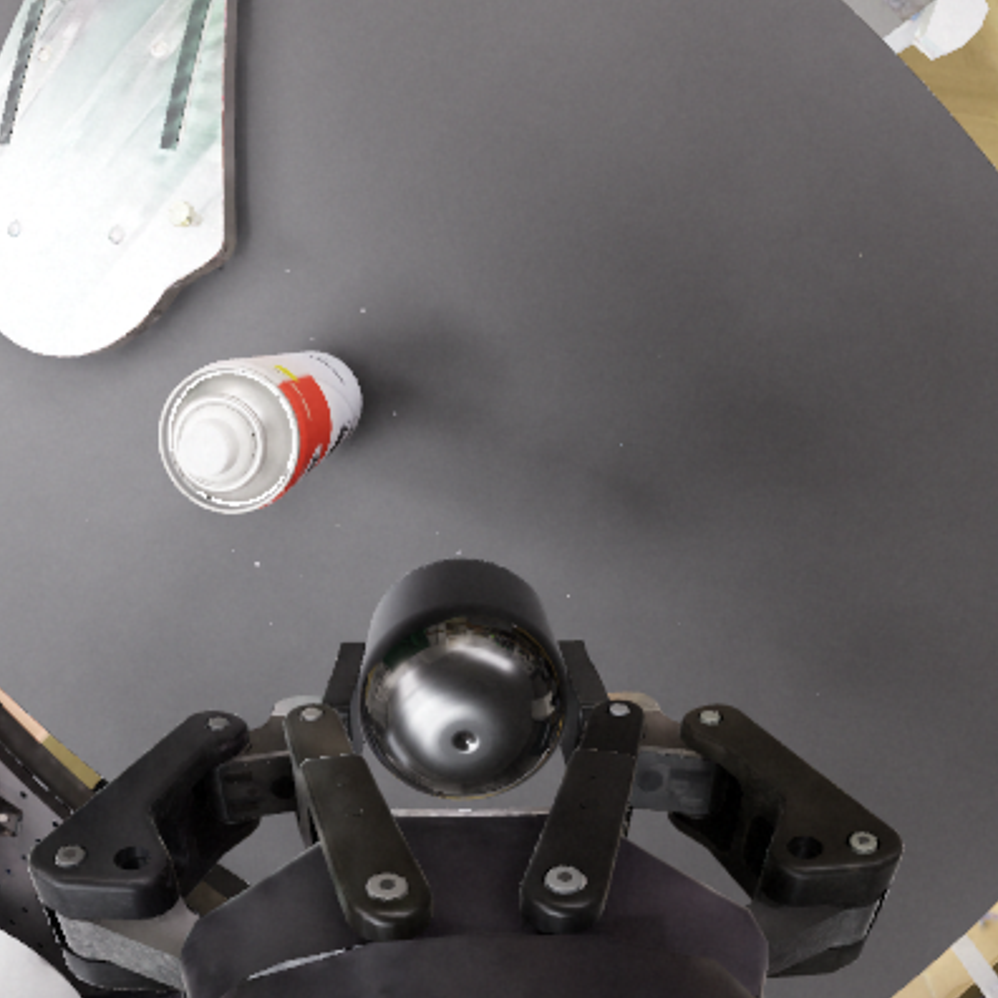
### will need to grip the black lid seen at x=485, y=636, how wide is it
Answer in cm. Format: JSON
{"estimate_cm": 4.7}

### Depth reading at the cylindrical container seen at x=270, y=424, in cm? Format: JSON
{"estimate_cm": 22.8}

